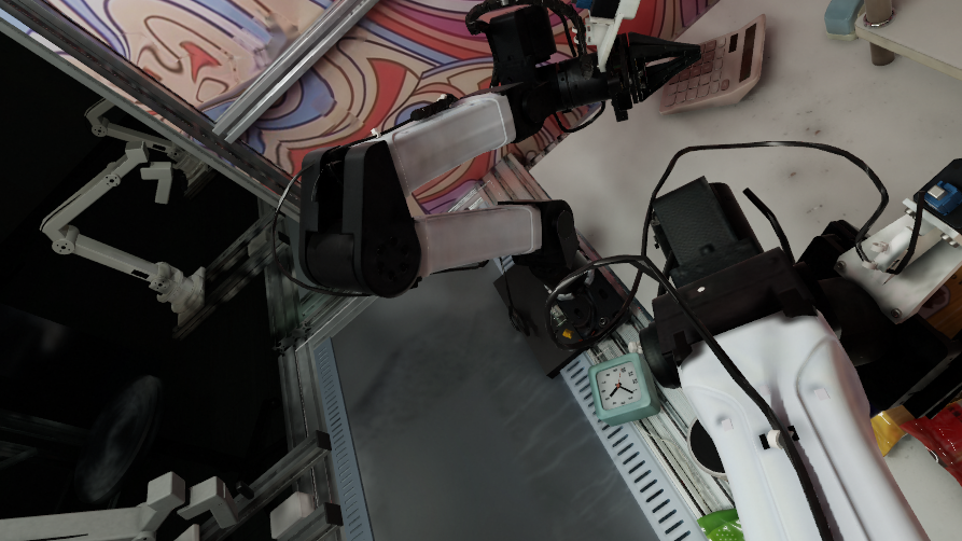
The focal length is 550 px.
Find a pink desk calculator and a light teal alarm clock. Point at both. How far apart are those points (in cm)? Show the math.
Pink desk calculator: pixel (701, 80), depth ~ 77.6 cm
Light teal alarm clock: pixel (635, 385), depth ~ 60.6 cm
Difference in the image plane ~ 40.7 cm
Depth difference = 77.6 - 60.6 = 17.0 cm
Straight-line distance = sqrt(difference in the image plane**2 + depth difference**2) = sqrt(40.7**2 + 17.0**2) = 44.1 cm
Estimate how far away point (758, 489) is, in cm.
17.4
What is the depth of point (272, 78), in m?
0.724
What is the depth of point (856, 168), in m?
0.613
